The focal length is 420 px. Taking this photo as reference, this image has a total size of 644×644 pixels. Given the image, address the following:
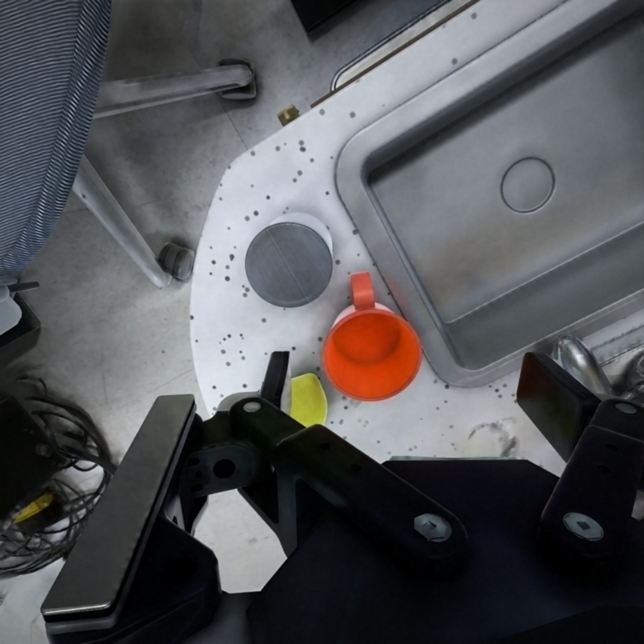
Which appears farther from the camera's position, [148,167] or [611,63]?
[148,167]

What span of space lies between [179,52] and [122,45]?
3.91 inches

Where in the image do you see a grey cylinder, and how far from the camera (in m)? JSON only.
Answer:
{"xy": [293, 273], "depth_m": 0.209}

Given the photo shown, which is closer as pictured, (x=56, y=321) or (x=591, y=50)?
(x=591, y=50)

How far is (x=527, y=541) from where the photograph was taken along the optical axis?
0.074 meters

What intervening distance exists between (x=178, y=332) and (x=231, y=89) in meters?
0.480

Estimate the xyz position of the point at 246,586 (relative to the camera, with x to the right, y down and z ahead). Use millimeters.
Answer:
(-203, 713, 1129)

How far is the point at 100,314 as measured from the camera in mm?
886

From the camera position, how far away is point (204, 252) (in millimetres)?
269

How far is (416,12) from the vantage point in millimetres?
704

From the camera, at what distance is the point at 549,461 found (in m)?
0.316

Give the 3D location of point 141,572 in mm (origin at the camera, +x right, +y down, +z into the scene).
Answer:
(-28, 39, 66)

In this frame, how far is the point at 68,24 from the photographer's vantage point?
345mm

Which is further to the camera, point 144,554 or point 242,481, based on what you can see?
point 242,481

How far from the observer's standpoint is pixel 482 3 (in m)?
0.224

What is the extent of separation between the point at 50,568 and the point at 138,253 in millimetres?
953

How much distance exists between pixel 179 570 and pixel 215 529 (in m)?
1.138

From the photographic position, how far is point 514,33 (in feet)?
0.748

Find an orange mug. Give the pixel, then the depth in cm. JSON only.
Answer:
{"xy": [382, 343], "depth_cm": 28.3}
